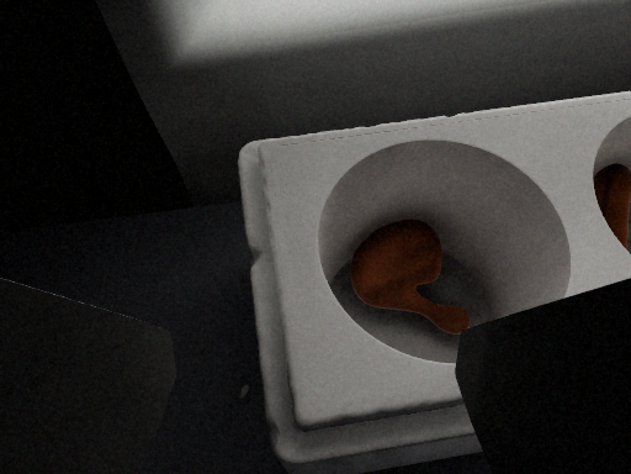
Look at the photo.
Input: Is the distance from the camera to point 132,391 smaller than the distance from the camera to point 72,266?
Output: yes
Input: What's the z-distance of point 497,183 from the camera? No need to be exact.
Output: approximately 24 cm
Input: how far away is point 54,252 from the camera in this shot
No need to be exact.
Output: approximately 35 cm
